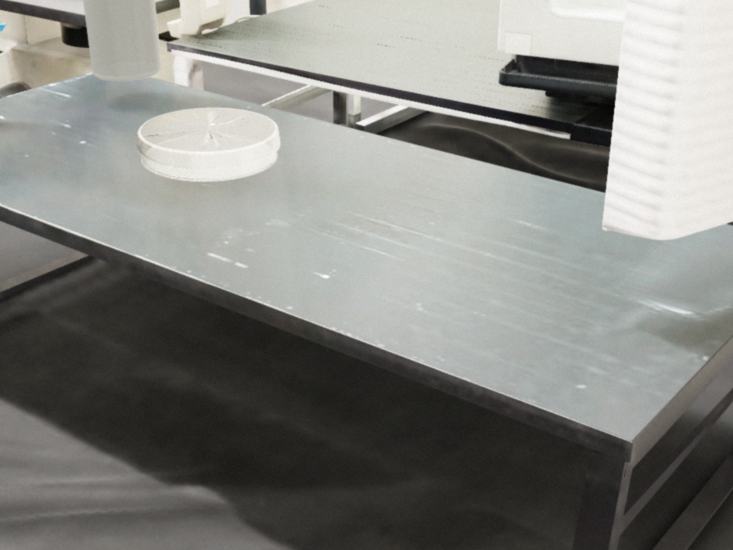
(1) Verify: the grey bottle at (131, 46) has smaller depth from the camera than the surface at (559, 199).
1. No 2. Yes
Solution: 1
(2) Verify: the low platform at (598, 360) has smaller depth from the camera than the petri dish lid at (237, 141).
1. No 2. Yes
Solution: 2
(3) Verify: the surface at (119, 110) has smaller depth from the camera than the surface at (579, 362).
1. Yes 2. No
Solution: 2
